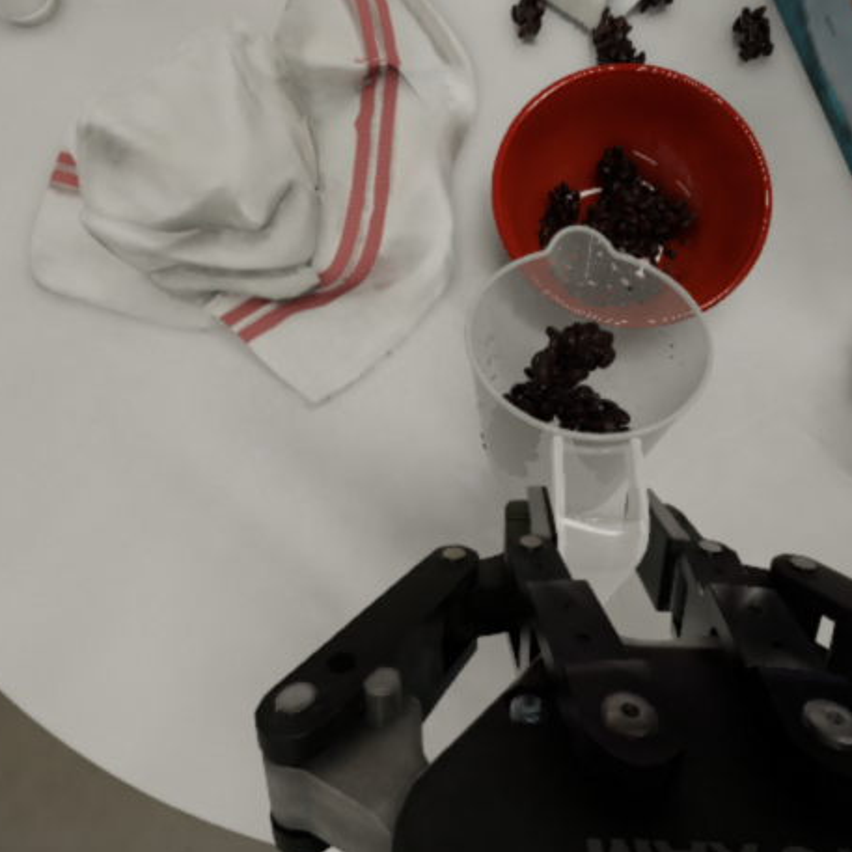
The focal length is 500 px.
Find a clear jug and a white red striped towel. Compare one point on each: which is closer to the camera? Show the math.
Clear jug: pixel (657, 329), depth ≈ 19.6 cm
White red striped towel: pixel (276, 224), depth ≈ 30.7 cm
Comparison: 19.6 < 30.7
Closer to the camera: clear jug
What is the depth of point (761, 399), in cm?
33.4
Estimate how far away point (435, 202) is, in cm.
34.0
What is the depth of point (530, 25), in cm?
34.7
